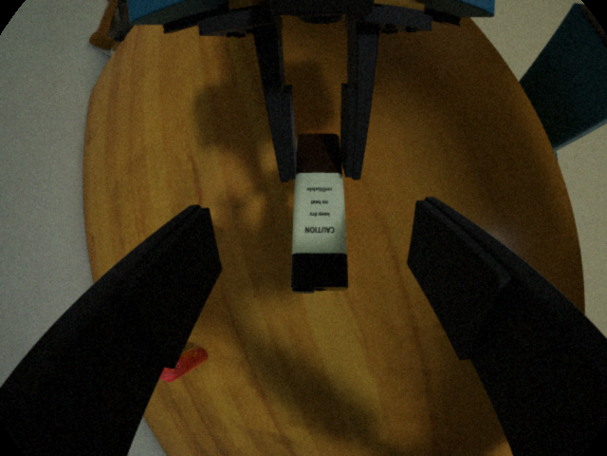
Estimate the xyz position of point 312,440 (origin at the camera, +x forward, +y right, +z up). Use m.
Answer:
(0.246, 0.012, -0.284)

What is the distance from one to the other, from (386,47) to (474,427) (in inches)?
18.70

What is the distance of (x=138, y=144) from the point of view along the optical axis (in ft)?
1.148

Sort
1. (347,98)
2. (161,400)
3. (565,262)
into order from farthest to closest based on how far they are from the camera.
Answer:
(161,400)
(565,262)
(347,98)

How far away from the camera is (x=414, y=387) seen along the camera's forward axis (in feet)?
0.699

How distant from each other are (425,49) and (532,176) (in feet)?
0.612

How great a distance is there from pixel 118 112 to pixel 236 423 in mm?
627

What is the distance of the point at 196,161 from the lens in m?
0.303

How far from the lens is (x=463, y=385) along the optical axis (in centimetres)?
19.5

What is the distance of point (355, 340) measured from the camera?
236 millimetres

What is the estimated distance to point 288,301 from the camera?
0.850 ft

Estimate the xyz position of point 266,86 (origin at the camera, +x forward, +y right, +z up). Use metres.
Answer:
(0.084, -0.014, 0.054)

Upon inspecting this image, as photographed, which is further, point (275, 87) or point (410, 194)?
point (410, 194)

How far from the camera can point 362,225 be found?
0.777 ft

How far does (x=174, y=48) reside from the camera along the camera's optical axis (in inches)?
13.41

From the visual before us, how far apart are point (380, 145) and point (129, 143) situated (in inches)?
16.78

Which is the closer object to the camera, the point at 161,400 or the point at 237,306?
the point at 237,306
